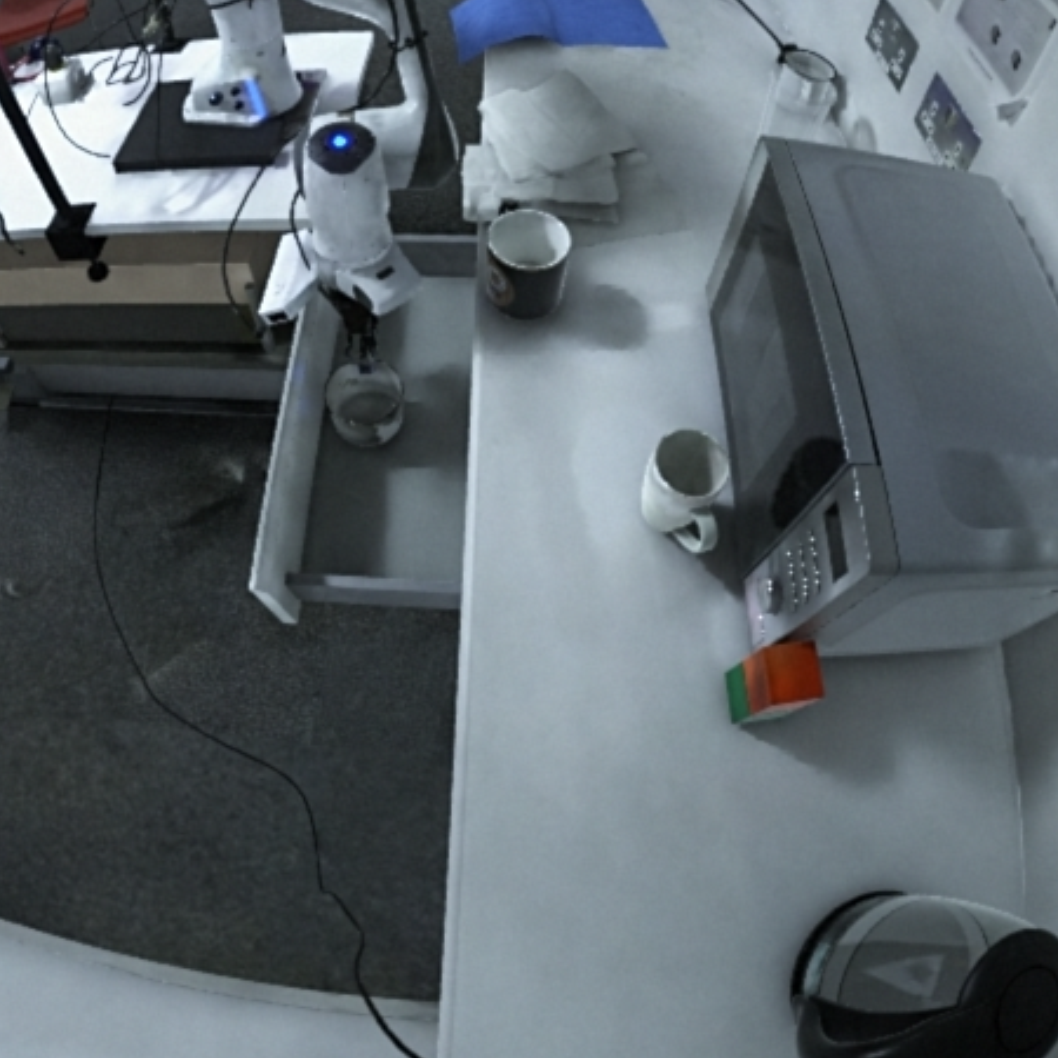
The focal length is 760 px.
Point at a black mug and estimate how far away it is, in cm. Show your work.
Position in the image: (537, 238)
Edges: (529, 209), (529, 319)
Size in the image = 319 − 209 = 110 px
Actual size ≈ 12.5 cm
Depth = focal length × actual size / size in the image = 760 × 12.5 / 110 = 86.4 cm
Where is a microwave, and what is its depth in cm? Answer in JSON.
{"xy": [892, 466], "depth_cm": 46.7}
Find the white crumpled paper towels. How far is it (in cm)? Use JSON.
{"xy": [558, 142], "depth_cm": 98.5}
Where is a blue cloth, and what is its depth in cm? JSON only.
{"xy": [546, 15], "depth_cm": 118.0}
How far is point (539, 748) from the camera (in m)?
0.620
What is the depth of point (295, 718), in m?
1.478
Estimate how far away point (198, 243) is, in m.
1.373
